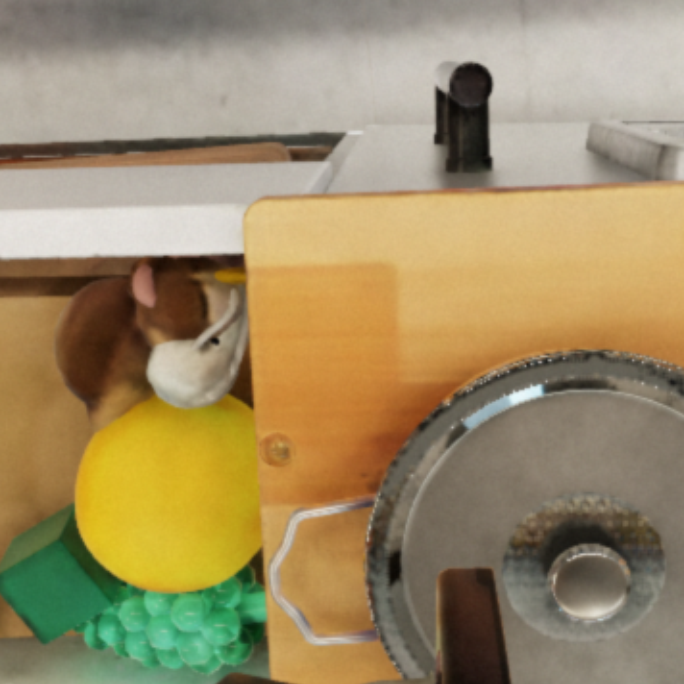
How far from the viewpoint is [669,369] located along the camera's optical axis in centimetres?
26.6

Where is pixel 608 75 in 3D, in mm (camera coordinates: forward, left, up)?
(843, -180, 180)

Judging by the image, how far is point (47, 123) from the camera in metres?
0.87

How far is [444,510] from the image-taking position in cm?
27.7

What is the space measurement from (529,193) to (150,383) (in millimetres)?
122

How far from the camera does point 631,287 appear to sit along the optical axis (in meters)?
0.30

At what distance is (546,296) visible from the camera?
11.71 inches

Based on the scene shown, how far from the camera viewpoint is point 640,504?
10.73 inches

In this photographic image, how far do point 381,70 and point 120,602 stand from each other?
0.53m

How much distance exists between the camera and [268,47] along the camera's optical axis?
85.0cm

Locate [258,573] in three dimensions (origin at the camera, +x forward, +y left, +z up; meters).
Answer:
(0.426, 0.029, -0.080)

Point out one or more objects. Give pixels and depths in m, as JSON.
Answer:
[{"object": "brown white plush toy", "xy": [195, 341], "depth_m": 0.340}]

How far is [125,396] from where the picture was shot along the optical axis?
0.36 meters
